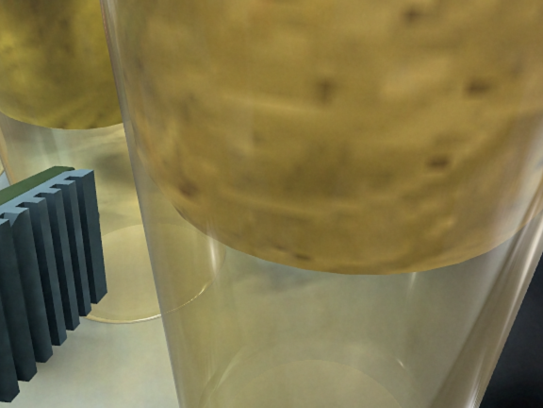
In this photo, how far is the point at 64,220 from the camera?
7.6cm

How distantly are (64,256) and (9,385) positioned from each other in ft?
0.064

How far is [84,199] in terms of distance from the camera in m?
0.081

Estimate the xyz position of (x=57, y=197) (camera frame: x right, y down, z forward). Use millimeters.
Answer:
(-32, -1, 73)

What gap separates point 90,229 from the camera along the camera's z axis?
8.4 centimetres

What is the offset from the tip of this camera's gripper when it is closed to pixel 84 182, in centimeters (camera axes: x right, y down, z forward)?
(-4.0, -1.2, -0.2)

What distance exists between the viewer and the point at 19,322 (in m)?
0.067

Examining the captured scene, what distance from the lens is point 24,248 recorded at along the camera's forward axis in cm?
6.7

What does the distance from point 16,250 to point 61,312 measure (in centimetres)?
1.5

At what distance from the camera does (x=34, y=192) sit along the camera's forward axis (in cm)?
7.2

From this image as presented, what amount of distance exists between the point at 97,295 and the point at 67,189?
0.87 inches

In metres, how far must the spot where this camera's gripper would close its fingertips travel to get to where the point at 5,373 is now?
0.049

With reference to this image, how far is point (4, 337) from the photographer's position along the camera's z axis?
2.51 inches

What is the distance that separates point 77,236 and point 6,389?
0.024 metres

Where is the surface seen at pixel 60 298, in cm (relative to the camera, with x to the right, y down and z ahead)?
(-3.2, 1.5, 7.6)

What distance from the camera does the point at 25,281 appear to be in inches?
2.68

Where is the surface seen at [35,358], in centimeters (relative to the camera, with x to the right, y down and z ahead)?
(-3.5, 2.3, 7.3)

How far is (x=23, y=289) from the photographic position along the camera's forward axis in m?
0.068
